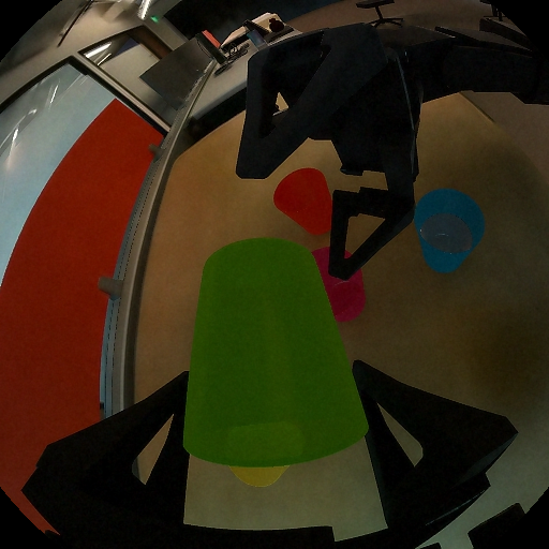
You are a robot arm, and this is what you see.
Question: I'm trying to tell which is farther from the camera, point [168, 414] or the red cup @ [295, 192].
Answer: The red cup @ [295, 192].

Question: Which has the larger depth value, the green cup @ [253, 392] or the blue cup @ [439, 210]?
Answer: The blue cup.

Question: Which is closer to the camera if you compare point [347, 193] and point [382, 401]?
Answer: Point [382, 401].

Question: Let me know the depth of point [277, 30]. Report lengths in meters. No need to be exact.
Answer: About 1.00 metres.

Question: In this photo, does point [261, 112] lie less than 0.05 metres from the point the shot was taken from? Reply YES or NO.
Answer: NO.

